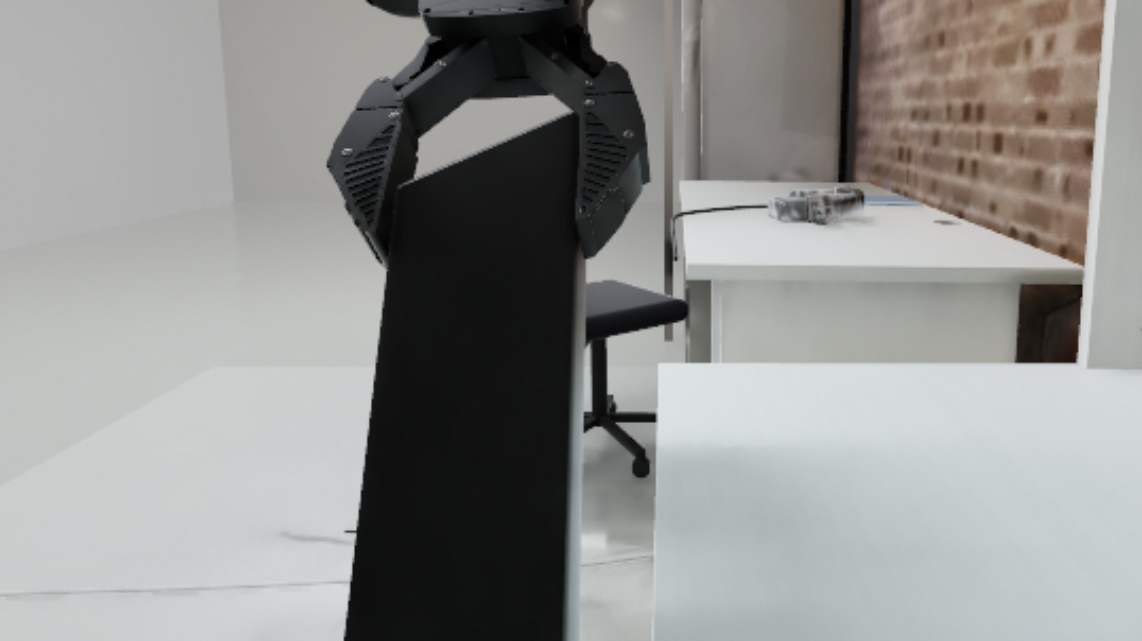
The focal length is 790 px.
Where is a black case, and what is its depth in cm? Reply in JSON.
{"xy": [493, 257], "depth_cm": 32.0}
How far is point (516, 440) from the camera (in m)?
0.278
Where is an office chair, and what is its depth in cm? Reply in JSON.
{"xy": [612, 317], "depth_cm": 208.1}
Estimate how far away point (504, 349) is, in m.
0.298
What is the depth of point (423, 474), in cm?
27.3
